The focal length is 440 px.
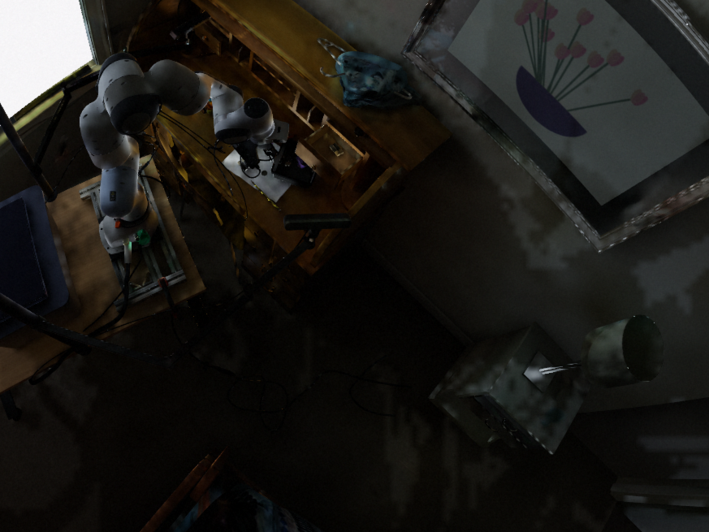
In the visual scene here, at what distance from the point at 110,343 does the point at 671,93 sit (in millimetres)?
1537

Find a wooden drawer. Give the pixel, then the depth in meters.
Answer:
(314, 145), 1.571 meters

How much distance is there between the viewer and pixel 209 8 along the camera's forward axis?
4.734ft

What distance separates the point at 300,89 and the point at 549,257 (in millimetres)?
1105

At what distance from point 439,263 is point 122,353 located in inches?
60.24

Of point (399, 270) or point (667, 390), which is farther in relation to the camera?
point (399, 270)

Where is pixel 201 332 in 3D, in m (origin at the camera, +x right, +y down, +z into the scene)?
(-0.386, 0.163, 1.046)

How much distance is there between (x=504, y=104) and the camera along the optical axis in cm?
122.9

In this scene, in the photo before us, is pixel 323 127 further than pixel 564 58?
Yes

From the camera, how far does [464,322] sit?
2.337m

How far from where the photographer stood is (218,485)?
1.450 m

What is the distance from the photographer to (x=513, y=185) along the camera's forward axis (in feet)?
4.784

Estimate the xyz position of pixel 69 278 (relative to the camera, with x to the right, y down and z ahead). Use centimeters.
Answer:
(-98.9, 3.6, 130.2)

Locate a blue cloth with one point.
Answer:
(360, 77)

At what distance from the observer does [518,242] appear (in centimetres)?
163.3

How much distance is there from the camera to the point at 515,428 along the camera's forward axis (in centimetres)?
178.5

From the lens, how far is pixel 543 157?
4.118 feet

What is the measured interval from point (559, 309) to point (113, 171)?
172.8cm

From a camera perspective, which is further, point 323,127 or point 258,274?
point 258,274
